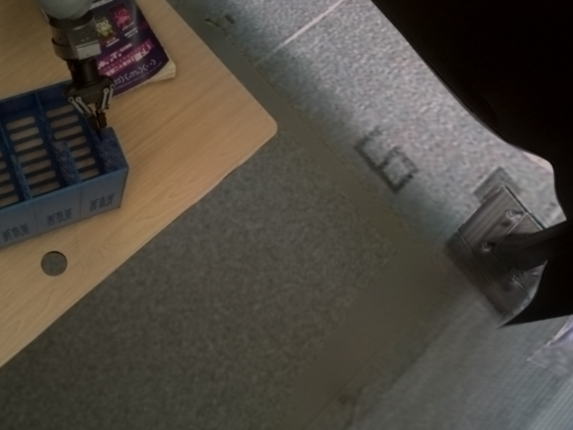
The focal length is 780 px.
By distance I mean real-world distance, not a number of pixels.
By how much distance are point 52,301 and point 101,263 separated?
0.116 meters

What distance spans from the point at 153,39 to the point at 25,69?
27.0 centimetres

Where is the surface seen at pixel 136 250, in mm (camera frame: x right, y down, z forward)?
(-299, 70, 1557)

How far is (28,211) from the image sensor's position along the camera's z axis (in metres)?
1.308

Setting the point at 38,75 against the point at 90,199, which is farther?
the point at 38,75

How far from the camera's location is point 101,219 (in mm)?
1554

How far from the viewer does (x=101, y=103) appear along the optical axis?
1.407 meters

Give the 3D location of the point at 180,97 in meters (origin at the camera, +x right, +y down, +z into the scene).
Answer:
(-0.227, -0.251, 1.656)

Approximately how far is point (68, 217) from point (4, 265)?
154 millimetres

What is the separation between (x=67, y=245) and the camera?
1.525 meters

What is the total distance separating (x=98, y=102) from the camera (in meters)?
1.426

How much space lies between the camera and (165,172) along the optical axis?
1609 mm

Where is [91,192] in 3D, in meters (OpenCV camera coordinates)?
(-0.342, -0.040, 1.361)

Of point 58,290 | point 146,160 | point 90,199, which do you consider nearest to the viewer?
point 90,199

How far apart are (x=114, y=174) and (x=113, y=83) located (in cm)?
19.2

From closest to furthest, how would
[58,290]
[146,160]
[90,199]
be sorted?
[90,199] < [58,290] < [146,160]

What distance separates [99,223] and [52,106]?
262 millimetres

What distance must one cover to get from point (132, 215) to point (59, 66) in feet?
1.147

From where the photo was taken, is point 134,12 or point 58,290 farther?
point 134,12

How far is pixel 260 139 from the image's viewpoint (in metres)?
1.681

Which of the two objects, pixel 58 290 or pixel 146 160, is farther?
pixel 146 160

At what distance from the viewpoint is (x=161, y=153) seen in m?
1.617

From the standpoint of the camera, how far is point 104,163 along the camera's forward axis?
153.8 cm
